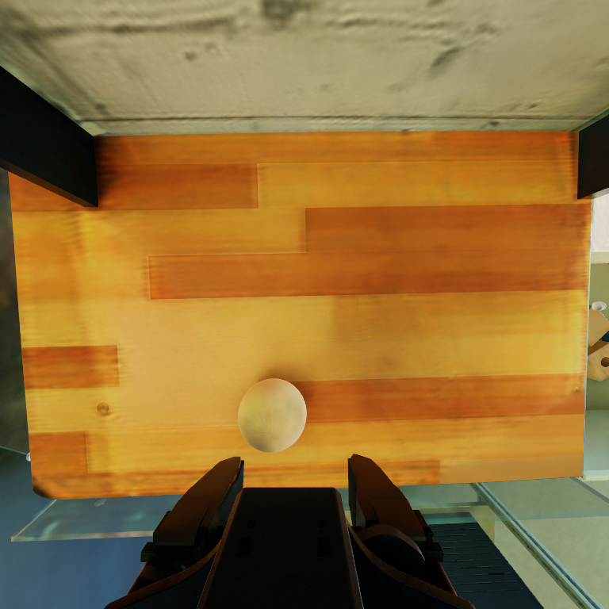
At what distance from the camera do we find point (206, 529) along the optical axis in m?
0.085

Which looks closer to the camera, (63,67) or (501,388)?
(63,67)

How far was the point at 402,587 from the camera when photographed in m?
0.066

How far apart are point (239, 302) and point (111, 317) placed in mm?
88

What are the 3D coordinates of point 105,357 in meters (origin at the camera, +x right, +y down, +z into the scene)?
(-0.137, 0.036, 0.174)

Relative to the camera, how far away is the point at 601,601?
0.782 m

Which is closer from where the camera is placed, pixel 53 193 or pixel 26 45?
pixel 26 45

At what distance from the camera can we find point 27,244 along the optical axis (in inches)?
6.67

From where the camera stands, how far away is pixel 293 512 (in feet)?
0.201

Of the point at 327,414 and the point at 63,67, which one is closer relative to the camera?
the point at 63,67

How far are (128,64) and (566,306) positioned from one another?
29.6 cm

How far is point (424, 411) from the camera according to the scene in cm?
18.2

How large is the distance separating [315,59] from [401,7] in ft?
0.124

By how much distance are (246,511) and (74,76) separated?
0.195 m

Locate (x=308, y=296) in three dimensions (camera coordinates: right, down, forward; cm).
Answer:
(0.2, -0.6, 17.6)

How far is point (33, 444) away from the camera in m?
0.176

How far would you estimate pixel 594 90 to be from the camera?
0.139m
